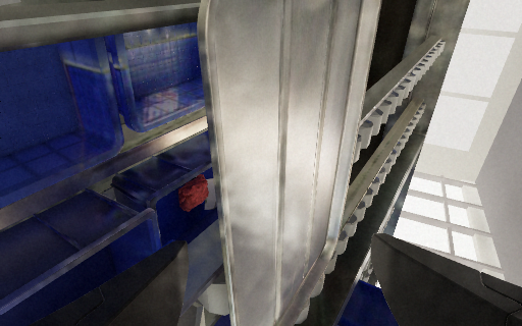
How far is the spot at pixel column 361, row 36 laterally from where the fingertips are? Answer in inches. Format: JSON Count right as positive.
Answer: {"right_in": 2.2}
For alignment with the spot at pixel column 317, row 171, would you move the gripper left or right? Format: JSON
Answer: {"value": "right"}
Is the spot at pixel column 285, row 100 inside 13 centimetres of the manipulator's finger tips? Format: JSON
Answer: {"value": true}
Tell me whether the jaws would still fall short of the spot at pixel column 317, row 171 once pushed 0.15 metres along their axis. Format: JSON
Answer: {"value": false}
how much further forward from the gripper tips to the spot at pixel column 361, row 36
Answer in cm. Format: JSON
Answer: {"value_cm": 10.8}
